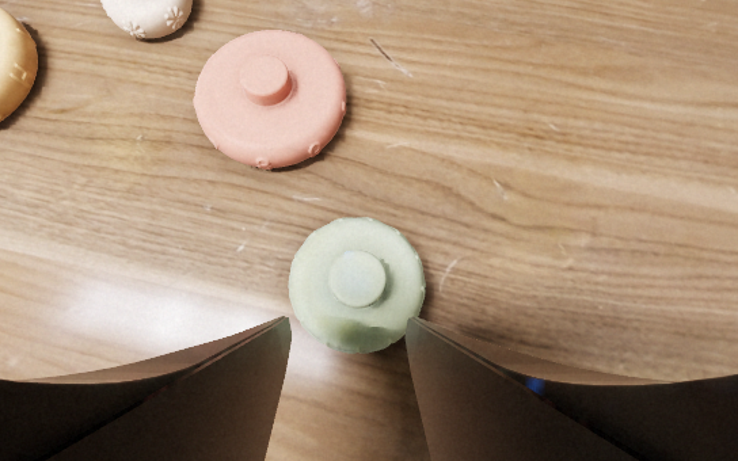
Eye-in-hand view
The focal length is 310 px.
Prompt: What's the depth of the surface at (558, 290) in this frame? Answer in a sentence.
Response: The camera is 16.8 cm from the surface at (558, 290).

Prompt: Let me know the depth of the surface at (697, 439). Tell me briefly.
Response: 2.3 cm.

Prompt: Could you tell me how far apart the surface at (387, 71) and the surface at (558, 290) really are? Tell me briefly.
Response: Roughly 16.0 cm.

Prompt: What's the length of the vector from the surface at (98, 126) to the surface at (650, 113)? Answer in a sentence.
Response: I get 32.9 cm.

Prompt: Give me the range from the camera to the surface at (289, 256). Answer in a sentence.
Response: The surface at (289, 256) sits about 16.4 cm away.

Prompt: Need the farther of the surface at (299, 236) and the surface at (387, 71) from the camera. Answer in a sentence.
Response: The surface at (387, 71) is the more distant one.

